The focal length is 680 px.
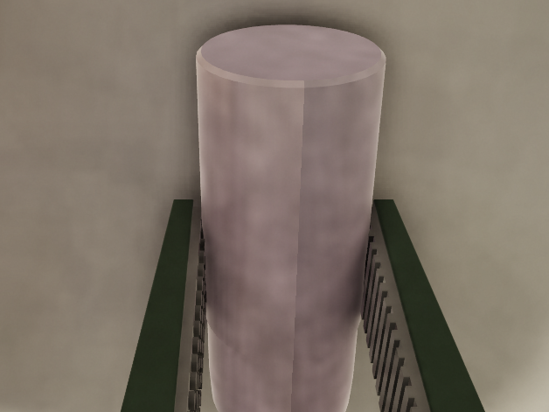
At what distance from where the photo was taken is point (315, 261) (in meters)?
0.140

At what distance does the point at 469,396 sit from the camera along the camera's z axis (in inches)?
4.60

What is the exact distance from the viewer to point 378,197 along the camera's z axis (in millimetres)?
182

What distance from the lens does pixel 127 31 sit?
0.509 ft

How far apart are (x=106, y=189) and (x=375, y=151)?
0.245 ft

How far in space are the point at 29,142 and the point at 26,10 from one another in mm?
34

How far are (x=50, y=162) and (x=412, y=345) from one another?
0.331 ft

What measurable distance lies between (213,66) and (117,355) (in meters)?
0.112

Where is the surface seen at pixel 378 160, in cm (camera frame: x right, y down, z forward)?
(2.7, -1.2, 17.6)

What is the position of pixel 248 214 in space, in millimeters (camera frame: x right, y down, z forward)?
(-5, 2, 135)

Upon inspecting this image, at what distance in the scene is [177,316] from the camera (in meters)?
0.129

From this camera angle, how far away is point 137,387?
11.5cm

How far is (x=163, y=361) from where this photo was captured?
0.394 feet

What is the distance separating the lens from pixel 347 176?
0.133m
